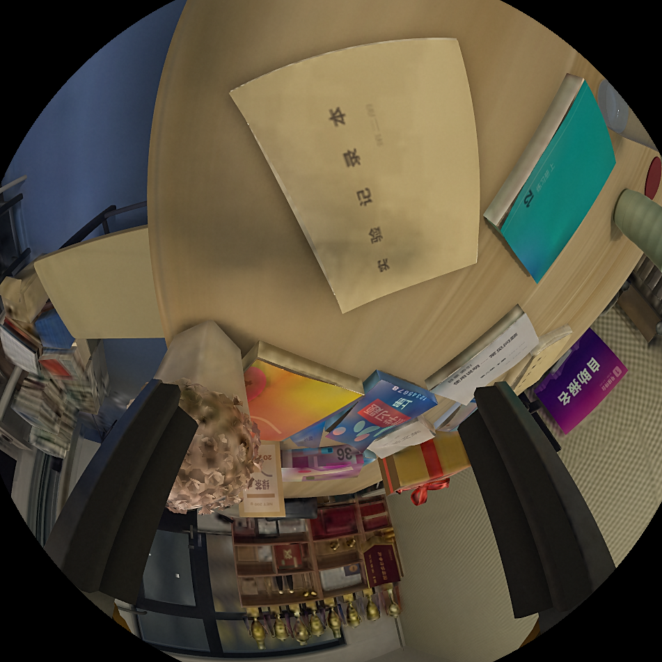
Operator: With the cream notepad at (x=380, y=137) as zero, what's the depth of the white booklet at (x=517, y=335)?
[A] 56.8cm
[B] 18.2cm
[C] 32.1cm
[D] 100.4cm
Robot: [B] 18.2cm
Operator: With point (x=274, y=178) as zero, what's the depth of point (x=415, y=345)?
[A] 16.0cm
[B] 24.4cm
Robot: [A] 16.0cm
Operator: With point (x=220, y=365) as zero, what's the depth of point (x=365, y=353)?
[A] 18.9cm
[B] 9.2cm
[C] 2.2cm
[D] 4.5cm
Robot: [B] 9.2cm
